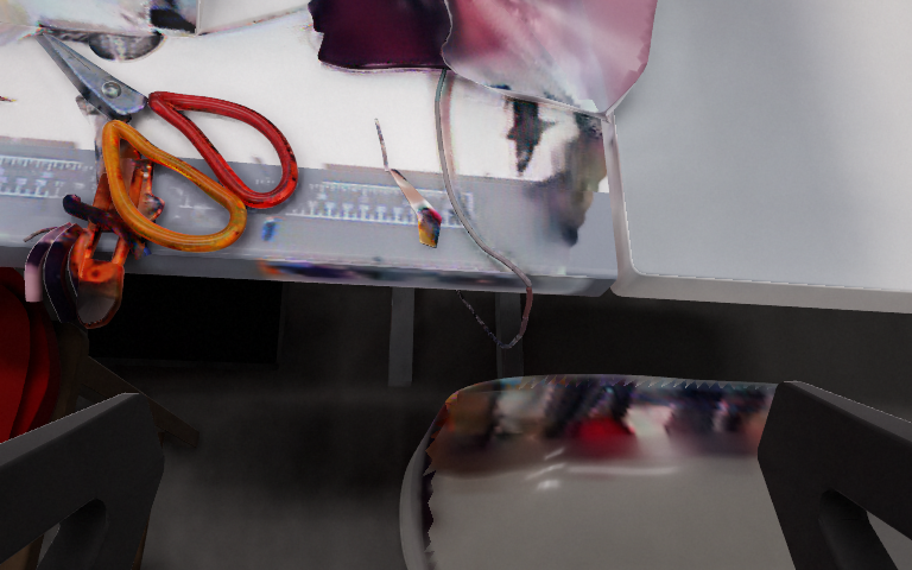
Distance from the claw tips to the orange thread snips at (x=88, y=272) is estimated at 30 cm.
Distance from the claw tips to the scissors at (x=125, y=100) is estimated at 35 cm.
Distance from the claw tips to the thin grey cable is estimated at 31 cm.
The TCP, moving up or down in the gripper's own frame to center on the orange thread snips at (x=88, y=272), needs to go 8 cm down.
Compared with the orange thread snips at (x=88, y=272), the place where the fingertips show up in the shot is lower.
